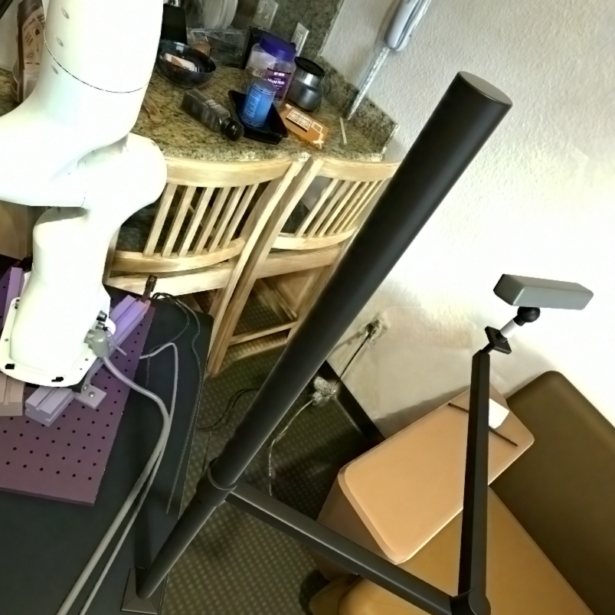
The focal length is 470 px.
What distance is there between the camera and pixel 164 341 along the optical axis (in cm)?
100.8

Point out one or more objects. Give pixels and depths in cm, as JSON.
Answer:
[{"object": "spice bottle", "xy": [210, 115], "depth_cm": 122.6}, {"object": "orange packet", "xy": [289, 117], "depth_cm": 145.5}]

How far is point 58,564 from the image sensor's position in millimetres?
657

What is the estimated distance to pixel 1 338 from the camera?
30.43 inches

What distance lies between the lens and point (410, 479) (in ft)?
3.581

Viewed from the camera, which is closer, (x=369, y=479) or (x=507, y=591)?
(x=369, y=479)

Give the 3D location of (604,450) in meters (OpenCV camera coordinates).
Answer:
(0.798, 0.387, 1.281)

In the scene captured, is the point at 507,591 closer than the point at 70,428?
No

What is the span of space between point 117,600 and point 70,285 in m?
0.485

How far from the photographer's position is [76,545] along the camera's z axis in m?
0.682

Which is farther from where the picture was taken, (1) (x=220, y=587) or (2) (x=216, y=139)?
(1) (x=220, y=587)

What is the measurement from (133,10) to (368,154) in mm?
1270

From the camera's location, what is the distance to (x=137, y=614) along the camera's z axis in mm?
657

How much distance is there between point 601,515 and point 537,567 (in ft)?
0.765

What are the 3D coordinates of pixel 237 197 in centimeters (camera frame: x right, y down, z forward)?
(-17.6, -27.5, 116.5)

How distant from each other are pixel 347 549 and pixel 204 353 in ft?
2.228

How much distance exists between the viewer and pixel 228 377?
1921 millimetres

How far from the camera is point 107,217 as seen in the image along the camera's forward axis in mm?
677
